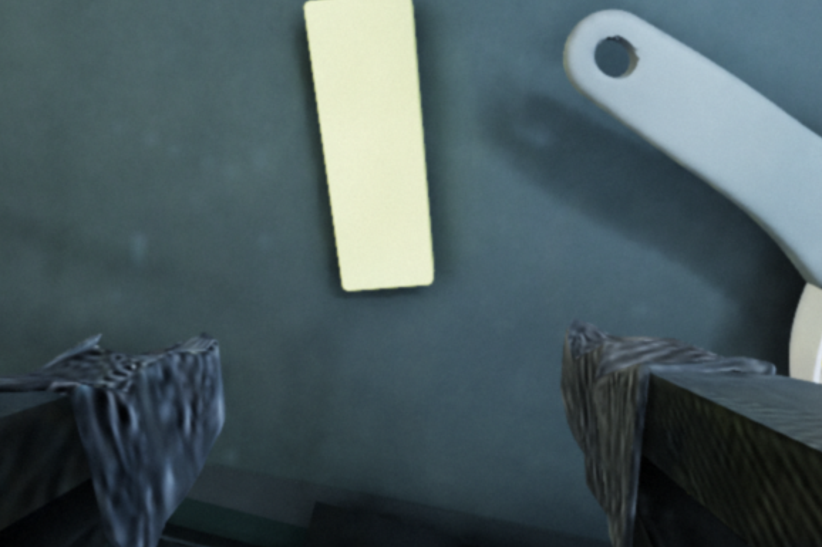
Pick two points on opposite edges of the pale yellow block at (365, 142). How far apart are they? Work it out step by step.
Physical span ≈ 2.7 cm
Endpoints: (323, 148), (423, 136)
Span in the image = √((423 − 323)² + (148 − 136)²) = 101 px
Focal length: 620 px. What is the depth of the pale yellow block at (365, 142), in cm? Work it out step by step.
Depth = focal length × physical span ÷ span in the image = 620 × 2.7 ÷ 101 = 16.6 cm
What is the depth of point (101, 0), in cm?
16.4
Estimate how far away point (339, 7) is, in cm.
15.3
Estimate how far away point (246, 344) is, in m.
0.193
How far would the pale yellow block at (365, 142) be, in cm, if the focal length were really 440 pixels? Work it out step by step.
Depth = focal length × physical span ÷ span in the image = 440 × 2.7 ÷ 101 = 11.8 cm
